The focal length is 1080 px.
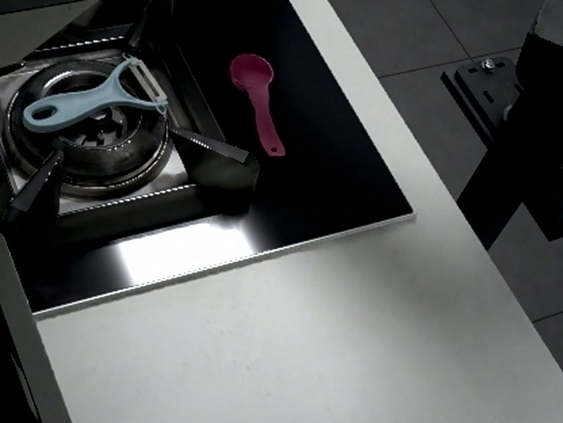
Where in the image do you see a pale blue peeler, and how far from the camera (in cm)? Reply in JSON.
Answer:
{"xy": [65, 114], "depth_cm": 91.0}

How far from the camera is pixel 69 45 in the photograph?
985 millimetres

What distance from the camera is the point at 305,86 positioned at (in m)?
1.052

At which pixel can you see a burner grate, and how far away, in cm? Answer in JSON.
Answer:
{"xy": [234, 182], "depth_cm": 91.7}

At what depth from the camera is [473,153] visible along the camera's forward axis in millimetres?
2173

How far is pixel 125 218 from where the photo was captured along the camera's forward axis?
0.897 m

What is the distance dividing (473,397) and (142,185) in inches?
12.97

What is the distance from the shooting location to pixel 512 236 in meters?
2.072

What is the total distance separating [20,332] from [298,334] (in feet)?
2.059

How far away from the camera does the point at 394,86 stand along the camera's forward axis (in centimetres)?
223.3

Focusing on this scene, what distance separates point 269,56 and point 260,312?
0.288 meters

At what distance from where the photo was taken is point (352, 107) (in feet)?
3.443

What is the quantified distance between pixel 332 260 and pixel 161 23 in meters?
0.269

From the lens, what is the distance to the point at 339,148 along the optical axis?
1015 millimetres

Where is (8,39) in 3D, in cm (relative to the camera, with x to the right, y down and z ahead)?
(-13.0, -8.2, 51.4)

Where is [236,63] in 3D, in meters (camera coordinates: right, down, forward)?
(-0.043, -0.141, 1.028)
